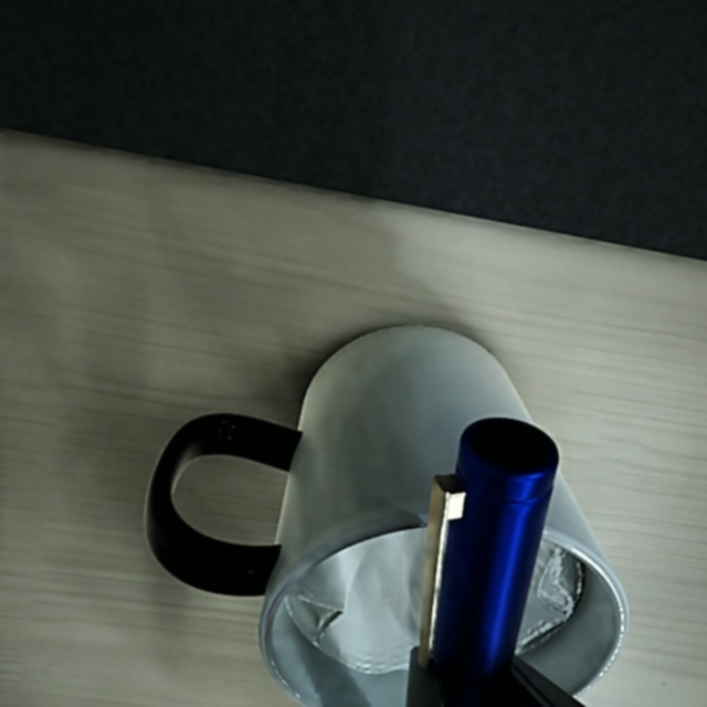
The z-distance from the camera to the white mug at <354, 458> is 12.2 centimeters.
The z-distance from the camera to point <242, 658> is 27.5 centimeters.
The z-distance from the camera to point <241, 628> is 26.2 centimeters.
The z-distance from the camera to point <595, 412> is 19.8 centimeters.
The z-distance from the camera to point <329, 329> is 18.1 centimeters.
The z-distance from the camera to point <151, 64> is 13.7 centimeters.
The estimated depth of point <88, 75> from the camera is 13.8 centimeters.
